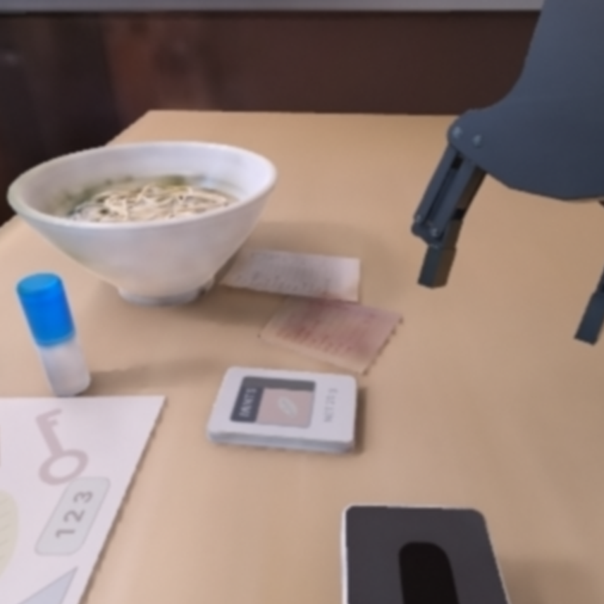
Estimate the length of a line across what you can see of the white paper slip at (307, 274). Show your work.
Actual span ≈ 12.1 cm
Endpoints: (232, 267), (359, 280)
Span in the image = √((359 − 232)² + (280 − 267)²) = 128 px
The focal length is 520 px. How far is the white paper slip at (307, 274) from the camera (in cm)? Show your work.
Depth = focal length × actual span / span in the image = 520 × 12.1 / 128 = 49.2 cm
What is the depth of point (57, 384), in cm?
34.0
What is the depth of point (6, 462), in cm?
29.8
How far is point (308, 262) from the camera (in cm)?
50.6
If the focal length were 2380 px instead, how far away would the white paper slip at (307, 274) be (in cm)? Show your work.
Depth = focal length × actual span / span in the image = 2380 × 12.1 / 128 = 225.0 cm
